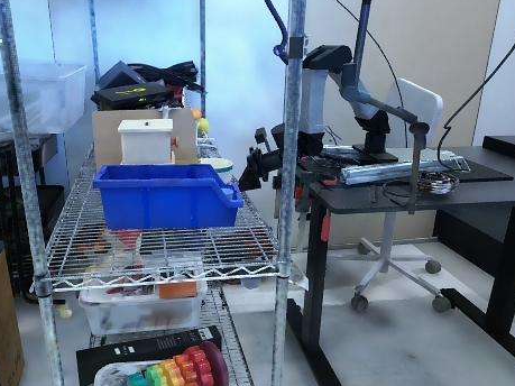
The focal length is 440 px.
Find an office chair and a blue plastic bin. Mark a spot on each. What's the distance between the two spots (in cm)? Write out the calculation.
Office chair: pixel (431, 265), depth ≈ 227.6 cm
Blue plastic bin: pixel (125, 203), depth ≈ 106.9 cm
Offset in the image plane ≈ 139.8 cm
Depth offset = 227.6 - 106.9 = 120.7 cm
Straight-line distance = √(offset in the image plane² + depth offset²) = √(139.8² + 120.7²) = 184.7 cm
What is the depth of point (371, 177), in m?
1.306
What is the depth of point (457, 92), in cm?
241.0
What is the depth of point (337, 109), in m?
2.342
